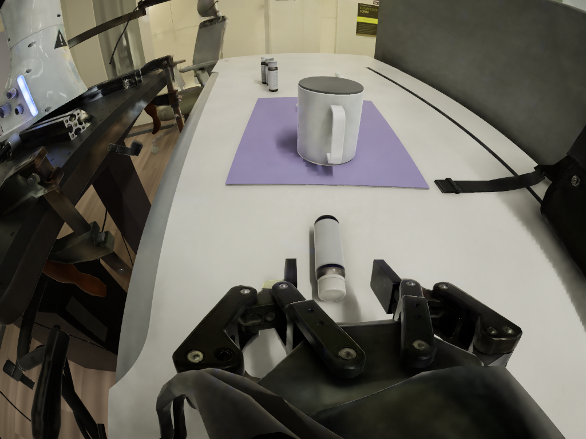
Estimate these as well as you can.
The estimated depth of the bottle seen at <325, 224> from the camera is 222 mm.
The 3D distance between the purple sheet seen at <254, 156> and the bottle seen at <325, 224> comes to 173 mm.
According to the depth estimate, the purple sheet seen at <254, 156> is 342 mm from the camera.
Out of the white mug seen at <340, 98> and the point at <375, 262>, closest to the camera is the point at <375, 262>.
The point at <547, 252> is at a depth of 214 mm.
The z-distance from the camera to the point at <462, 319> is 97 mm.
